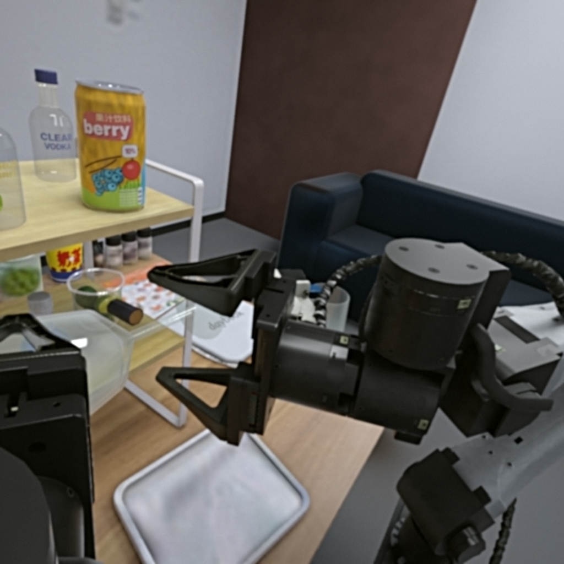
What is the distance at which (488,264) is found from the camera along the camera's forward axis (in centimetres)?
21.8

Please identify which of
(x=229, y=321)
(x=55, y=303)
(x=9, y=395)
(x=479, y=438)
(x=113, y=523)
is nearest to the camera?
(x=9, y=395)

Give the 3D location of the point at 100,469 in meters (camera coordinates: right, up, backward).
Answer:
(-0.234, -0.241, -0.493)

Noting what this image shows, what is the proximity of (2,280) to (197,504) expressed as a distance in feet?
1.823

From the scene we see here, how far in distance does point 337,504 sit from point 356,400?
0.341 m

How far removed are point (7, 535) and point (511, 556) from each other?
1684 millimetres

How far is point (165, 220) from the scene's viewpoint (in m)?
0.379

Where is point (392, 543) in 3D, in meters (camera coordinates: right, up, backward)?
(0.132, -0.312, -0.457)

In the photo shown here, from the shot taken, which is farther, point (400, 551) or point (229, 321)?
point (229, 321)

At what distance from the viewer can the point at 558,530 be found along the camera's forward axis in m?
1.370

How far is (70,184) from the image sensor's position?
40.0 cm

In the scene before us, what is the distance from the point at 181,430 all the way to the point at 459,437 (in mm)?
1527

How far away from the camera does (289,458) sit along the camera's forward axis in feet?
1.821

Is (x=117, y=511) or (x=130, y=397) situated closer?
(x=117, y=511)

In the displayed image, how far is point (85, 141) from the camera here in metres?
0.322

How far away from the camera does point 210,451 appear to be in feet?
1.757

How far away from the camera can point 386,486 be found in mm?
1409
